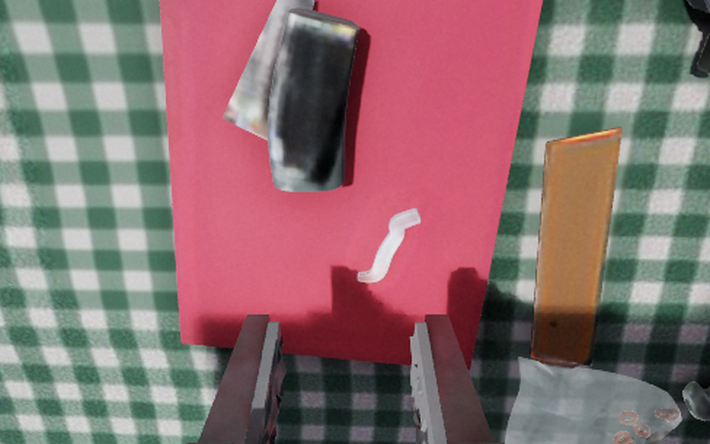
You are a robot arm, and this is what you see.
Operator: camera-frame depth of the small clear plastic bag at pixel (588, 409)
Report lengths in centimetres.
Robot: about 21.4 centimetres
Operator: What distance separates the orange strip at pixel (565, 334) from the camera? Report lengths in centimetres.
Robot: about 20.6 centimetres
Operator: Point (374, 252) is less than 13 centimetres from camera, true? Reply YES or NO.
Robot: NO
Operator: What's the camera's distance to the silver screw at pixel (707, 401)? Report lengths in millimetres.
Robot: about 204 millimetres
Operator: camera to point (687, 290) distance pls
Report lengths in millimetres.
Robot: about 199 millimetres
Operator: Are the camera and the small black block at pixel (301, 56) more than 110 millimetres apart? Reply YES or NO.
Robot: YES
